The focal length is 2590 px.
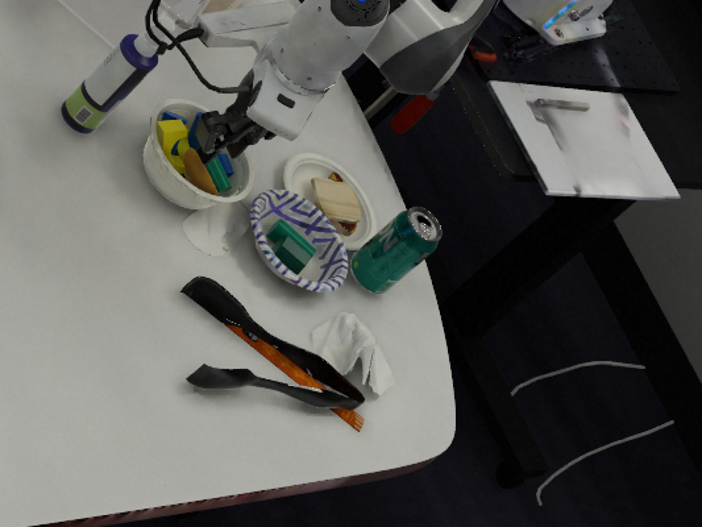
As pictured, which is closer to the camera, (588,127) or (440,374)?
(440,374)

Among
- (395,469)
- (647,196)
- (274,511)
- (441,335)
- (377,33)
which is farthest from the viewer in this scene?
(274,511)

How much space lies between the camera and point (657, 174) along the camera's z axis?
3.631 meters

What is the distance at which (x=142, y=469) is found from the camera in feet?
9.342

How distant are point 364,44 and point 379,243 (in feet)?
1.526

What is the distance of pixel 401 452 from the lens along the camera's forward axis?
315.9 cm

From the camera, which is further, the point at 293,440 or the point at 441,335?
the point at 441,335

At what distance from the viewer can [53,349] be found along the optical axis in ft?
9.403

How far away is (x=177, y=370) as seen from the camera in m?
2.980

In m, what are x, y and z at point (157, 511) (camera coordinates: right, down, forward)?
(-0.213, 0.273, 2.843)

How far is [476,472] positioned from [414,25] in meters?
1.747

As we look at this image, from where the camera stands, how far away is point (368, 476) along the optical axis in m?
3.107

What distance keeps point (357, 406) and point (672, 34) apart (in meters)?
1.076

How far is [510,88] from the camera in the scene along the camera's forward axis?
3.508m

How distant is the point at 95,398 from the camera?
2864 mm

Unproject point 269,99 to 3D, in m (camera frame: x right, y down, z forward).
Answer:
(-0.092, -0.184, 2.899)

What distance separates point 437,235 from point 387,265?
0.074 metres
